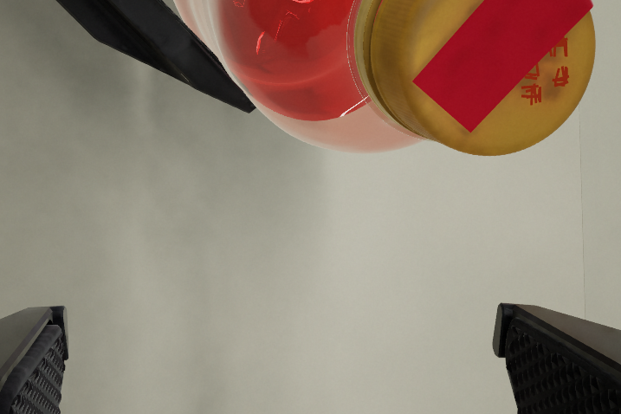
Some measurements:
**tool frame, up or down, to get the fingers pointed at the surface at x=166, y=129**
down

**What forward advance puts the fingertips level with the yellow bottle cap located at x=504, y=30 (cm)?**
4.1

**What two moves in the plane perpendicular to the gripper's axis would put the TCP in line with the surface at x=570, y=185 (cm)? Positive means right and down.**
12.7, 10.1

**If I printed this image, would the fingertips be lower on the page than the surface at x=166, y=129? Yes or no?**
Yes

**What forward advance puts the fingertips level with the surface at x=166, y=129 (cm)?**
18.8

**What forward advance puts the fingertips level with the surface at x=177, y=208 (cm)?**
17.6

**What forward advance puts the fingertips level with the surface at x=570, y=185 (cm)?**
23.3

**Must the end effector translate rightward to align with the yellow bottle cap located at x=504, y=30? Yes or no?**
Yes

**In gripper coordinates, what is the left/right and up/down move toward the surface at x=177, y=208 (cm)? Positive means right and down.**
-1.3, 7.8

